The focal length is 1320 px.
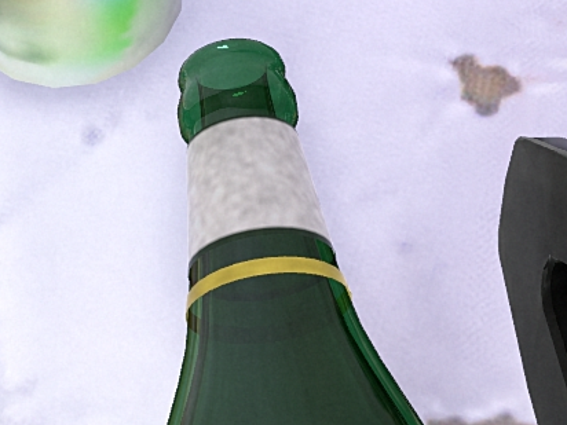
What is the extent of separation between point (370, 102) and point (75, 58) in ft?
0.26

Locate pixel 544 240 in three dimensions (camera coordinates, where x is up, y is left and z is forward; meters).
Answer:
(-0.002, -0.023, 0.124)

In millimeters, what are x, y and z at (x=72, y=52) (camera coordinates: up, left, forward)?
(41, 54, 336)

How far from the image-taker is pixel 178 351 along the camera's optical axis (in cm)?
32.4

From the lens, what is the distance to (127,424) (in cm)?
31.5

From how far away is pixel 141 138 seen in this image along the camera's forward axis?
0.35 metres

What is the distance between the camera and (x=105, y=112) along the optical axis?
35.5cm

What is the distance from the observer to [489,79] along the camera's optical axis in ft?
1.20

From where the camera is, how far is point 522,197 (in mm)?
131

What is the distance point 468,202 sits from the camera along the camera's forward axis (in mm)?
347

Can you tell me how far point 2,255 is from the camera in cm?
33.4
